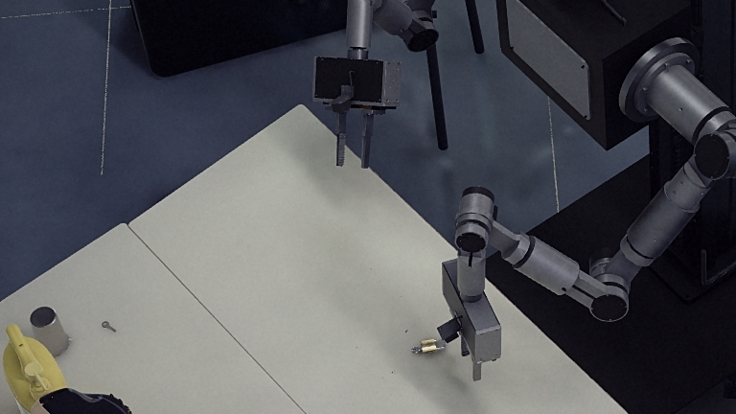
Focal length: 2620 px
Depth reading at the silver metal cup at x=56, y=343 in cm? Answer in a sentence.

The camera's distance to the silver metal cup at x=56, y=343 comes out to 445 centimetres.

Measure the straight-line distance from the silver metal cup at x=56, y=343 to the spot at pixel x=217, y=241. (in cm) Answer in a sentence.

Going straight from the silver metal cup at x=56, y=343 to the spot at pixel x=217, y=241 covers 35 centimetres.

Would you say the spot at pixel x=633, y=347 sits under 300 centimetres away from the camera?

no

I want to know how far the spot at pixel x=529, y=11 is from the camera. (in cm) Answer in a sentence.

The spot at pixel x=529, y=11 is at a depth of 425 centimetres.

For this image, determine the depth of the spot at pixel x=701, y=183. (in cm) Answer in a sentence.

The spot at pixel x=701, y=183 has a depth from the camera of 405 centimetres.

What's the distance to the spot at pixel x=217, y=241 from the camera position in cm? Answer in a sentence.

Looking through the camera, the spot at pixel x=217, y=241 is about 459 centimetres away.

